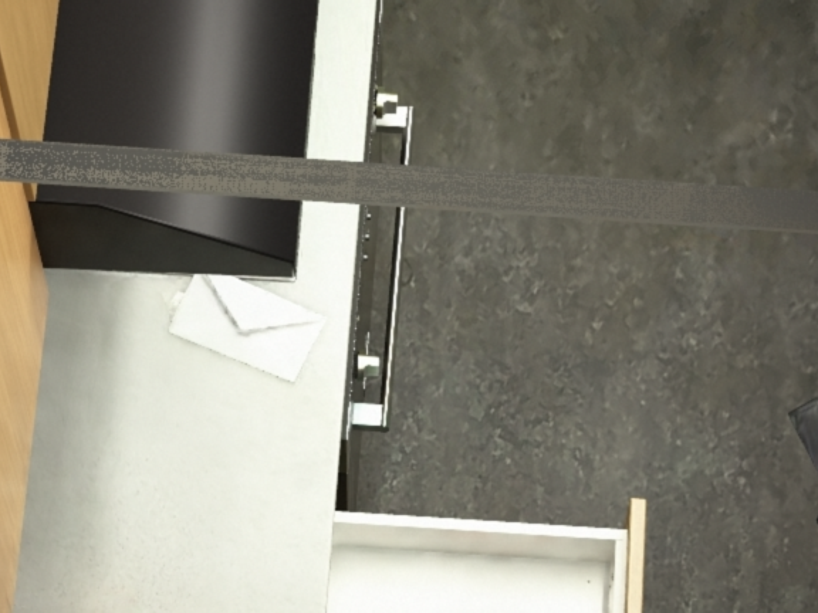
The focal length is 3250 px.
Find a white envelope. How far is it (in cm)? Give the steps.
Pixel: (233, 312)
Edges: (176, 294), (310, 350)
Span in the image = sqrt((310 - 176)^2 + (350 - 294)^2) = 145 px
True span ≈ 17.3 cm
Distance = focal length * true span / span in the image = 3250 * 17.3 / 145 = 387.8 cm
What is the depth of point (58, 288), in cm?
382.0
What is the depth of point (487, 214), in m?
4.80
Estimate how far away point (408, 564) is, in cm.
385.9
